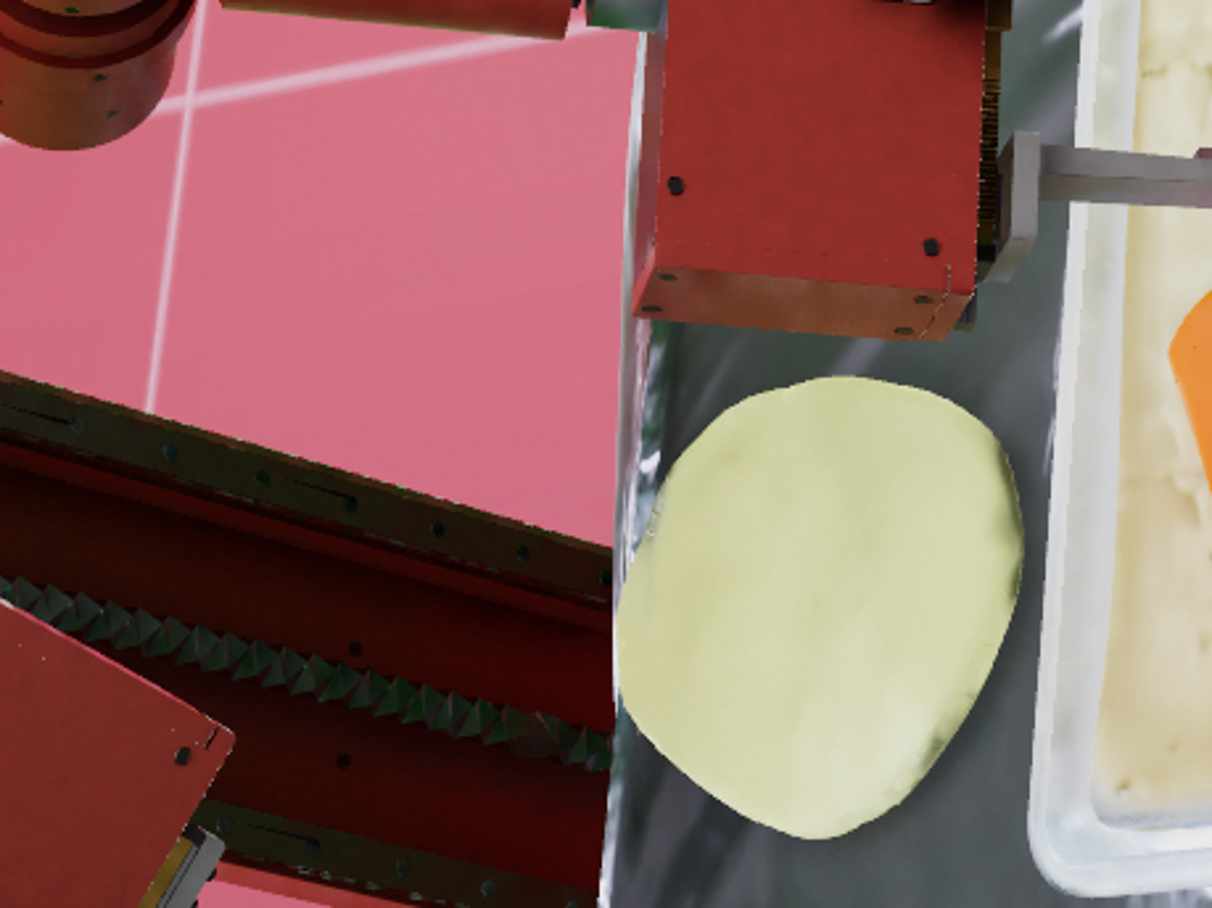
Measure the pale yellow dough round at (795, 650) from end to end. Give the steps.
True span ≈ 11.6 cm
Edges: (733, 807), (902, 385)
Span in the image = √((902 - 733)² + (807 - 385)²) = 455 px
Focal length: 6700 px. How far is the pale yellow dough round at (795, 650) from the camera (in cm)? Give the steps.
Distance = focal length · true span / span in the image = 6700 · 11.6 / 455 = 170.8 cm
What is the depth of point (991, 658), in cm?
167.4
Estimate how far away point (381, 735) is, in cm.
235.3
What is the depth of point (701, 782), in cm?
170.9
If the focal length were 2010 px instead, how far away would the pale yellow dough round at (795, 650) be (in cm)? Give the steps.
Distance = focal length · true span / span in the image = 2010 · 11.6 / 455 = 51.2 cm
